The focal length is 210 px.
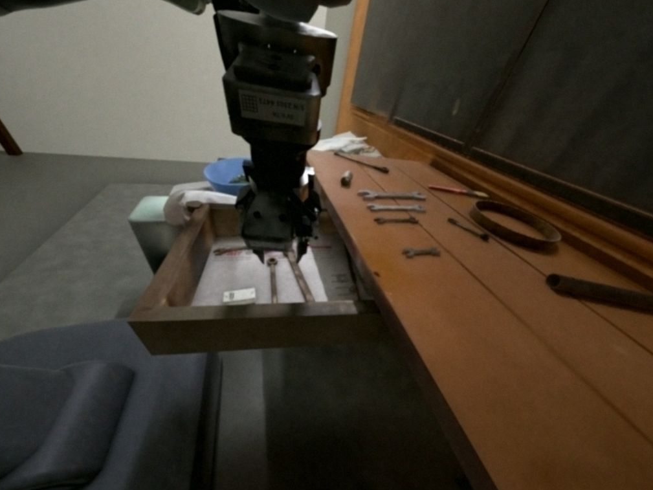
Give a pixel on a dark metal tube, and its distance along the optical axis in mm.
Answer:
(625, 293), 299 mm

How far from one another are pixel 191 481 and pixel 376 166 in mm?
832

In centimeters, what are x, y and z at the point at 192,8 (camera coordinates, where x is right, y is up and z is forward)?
(-24.6, 42.9, 38.3)

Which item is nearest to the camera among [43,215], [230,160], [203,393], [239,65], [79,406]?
[239,65]

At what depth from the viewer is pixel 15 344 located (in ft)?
1.771

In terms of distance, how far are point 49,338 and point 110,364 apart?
0.261 m

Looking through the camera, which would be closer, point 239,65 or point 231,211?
point 239,65

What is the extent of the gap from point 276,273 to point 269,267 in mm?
23

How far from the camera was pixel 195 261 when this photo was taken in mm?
349

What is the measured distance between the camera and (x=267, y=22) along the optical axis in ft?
0.481

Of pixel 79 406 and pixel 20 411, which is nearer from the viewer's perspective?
pixel 20 411

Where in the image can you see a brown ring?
(555, 235)

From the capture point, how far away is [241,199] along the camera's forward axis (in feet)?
0.712

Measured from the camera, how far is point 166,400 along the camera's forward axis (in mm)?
499

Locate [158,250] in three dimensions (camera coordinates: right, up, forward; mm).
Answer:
(-603, -19, 757)

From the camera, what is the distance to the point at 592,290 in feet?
0.978

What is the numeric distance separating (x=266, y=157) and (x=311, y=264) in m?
0.283

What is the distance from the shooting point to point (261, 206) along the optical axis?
175 mm

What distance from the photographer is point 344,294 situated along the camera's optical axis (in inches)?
15.24
